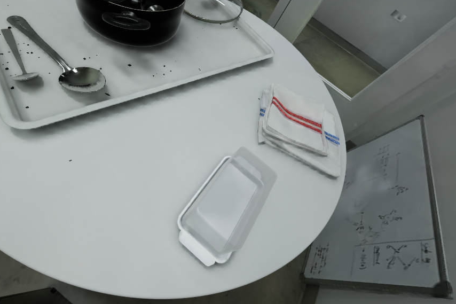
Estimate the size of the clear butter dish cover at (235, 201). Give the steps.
Real size ≈ 15.0 cm
Opposite edges: (203, 243), (265, 163)
Apparent size = √((265 - 203)² + (243 - 163)²) = 101 px
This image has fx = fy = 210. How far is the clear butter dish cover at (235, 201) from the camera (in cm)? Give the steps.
Depth = focal length · real size / apparent size = 210 · 15.0 / 101 = 31.2 cm
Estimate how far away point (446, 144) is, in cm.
93.9
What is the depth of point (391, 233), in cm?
80.4
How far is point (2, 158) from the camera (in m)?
0.299
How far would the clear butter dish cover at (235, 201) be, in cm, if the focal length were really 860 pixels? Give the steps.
Depth = focal length · real size / apparent size = 860 · 15.0 / 101 = 127.7 cm
